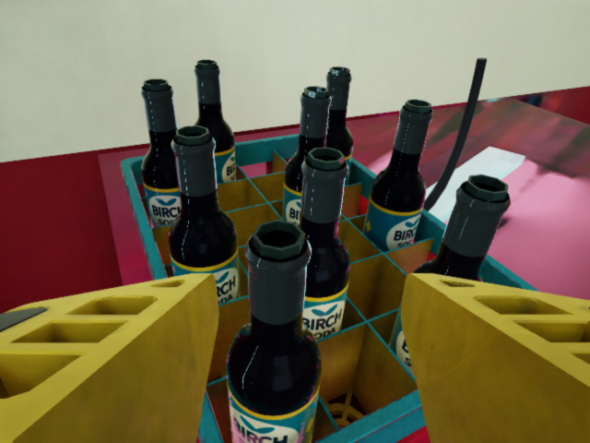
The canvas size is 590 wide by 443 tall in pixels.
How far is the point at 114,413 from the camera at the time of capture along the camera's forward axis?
0.146 feet

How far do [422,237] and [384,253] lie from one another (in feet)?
0.209

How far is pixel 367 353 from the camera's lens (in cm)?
30.0

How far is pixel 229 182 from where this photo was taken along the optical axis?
45.9 cm

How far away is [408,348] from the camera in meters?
0.089

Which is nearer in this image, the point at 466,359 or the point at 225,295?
the point at 466,359

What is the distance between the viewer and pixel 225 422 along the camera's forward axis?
273mm

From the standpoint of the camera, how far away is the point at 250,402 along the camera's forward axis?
0.189 metres

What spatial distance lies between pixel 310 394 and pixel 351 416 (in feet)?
0.484

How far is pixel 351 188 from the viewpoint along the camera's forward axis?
0.472 metres

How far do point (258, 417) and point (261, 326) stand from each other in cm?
5.4

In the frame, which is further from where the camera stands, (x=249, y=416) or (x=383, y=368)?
(x=383, y=368)

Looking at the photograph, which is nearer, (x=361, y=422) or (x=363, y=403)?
(x=361, y=422)

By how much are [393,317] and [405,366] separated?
0.050 m

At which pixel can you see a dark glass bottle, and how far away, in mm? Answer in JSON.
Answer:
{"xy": [466, 244], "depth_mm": 216}

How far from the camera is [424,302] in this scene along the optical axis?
79 mm

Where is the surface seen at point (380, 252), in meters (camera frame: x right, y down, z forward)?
(0.081, 0.029, 0.364)

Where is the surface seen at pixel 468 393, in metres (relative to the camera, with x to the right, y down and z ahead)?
(0.028, 0.027, 0.061)
